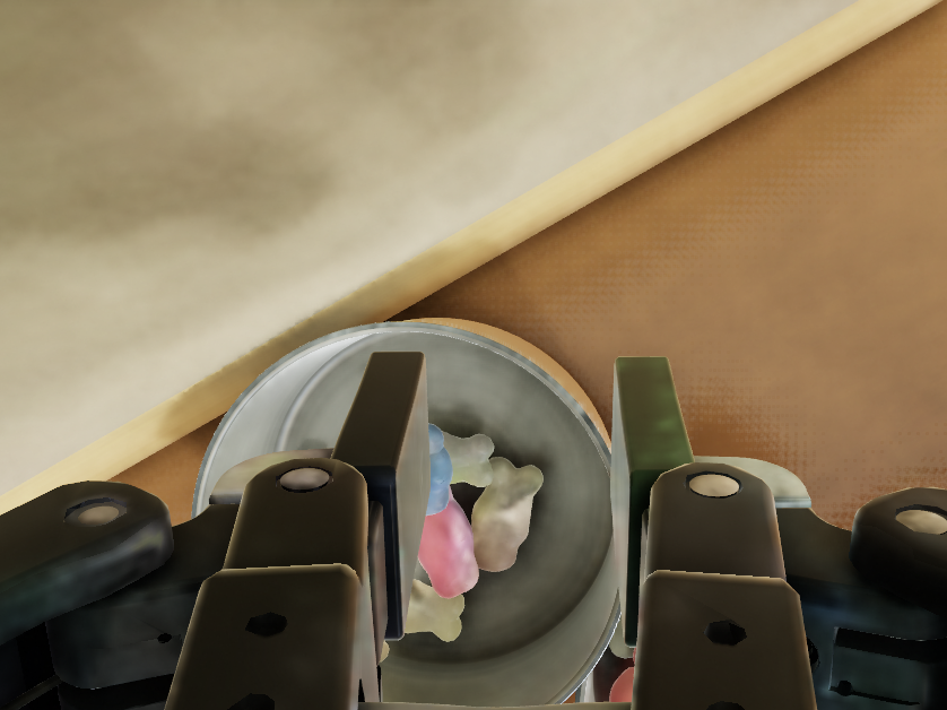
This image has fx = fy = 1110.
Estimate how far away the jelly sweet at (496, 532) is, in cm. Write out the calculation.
Real size ~ 2.3 cm
Endpoints: (486, 570), (515, 468)
Apparent size = sqrt((515 - 486)**2 + (570 - 468)**2) = 106 px
Distance from the camera = focal length * real size / apparent size = 1110 * 2.3 / 106 = 24.1 cm
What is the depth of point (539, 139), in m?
0.18
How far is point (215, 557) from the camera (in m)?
0.10
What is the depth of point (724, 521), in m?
0.10
